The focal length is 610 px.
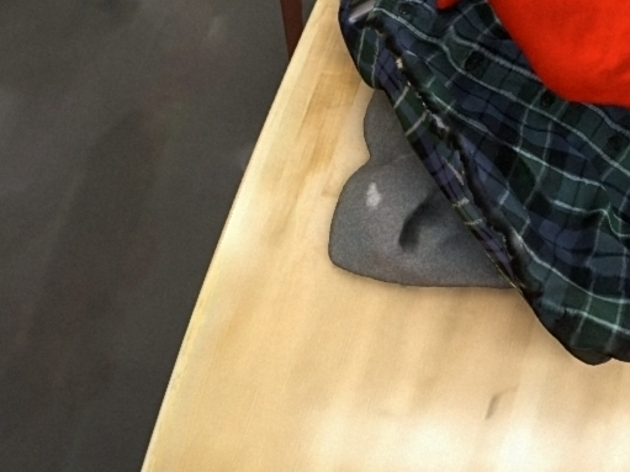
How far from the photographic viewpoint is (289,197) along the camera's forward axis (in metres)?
0.689

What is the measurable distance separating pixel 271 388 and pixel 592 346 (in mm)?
336

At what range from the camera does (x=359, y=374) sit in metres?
0.624

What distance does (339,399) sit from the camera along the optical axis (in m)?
0.620

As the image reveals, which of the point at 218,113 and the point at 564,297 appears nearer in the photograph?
the point at 564,297

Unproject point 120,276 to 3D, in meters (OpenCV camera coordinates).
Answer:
(-0.596, 0.130, 1.794)

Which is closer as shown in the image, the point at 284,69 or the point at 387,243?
the point at 387,243

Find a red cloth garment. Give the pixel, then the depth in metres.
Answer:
[603, 21], 0.258 metres

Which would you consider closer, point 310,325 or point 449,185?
point 449,185

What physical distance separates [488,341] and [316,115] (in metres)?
0.329

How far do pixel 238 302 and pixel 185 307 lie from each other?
1.111 meters

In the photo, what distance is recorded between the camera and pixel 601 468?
55.0 cm

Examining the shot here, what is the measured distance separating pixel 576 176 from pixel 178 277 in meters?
1.416

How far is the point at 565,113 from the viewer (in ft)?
1.734

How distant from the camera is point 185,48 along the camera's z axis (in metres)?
1.996

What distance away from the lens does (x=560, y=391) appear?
0.580 meters

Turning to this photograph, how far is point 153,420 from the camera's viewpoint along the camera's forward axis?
1651 mm

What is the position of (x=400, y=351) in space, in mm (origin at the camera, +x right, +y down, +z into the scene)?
(87, 122, 622)
